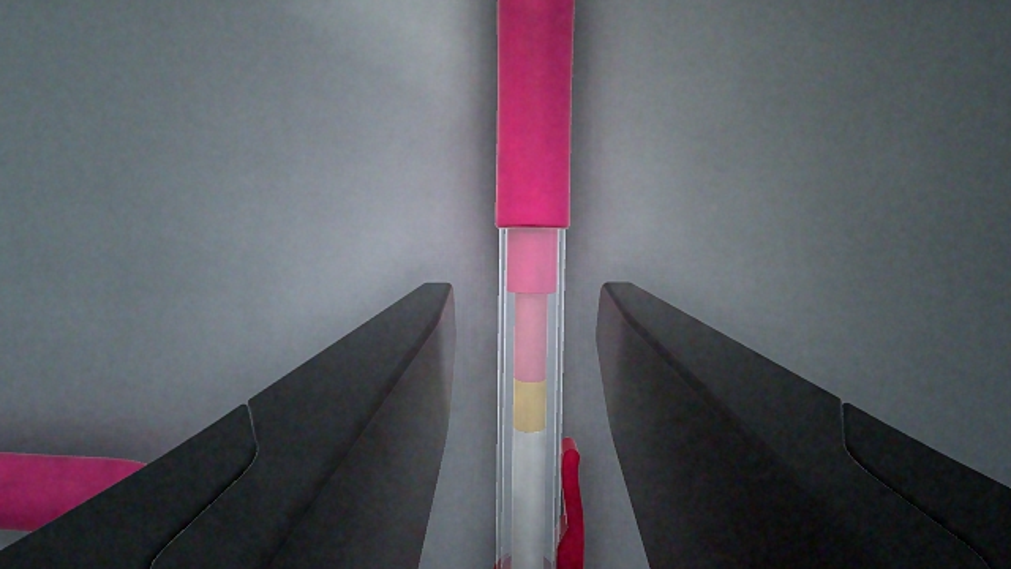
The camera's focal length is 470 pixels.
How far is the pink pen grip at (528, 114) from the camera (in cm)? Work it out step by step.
True span ≈ 1.1 cm
Endpoints: (497, 114), (571, 114)
Span in the image = 571 − 497 = 74 px
Distance from the camera = focal length × true span ÷ span in the image = 470 × 1.1 ÷ 74 = 7.0 cm
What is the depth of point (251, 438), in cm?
3.3
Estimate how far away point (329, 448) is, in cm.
3.2
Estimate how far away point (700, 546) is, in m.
0.041
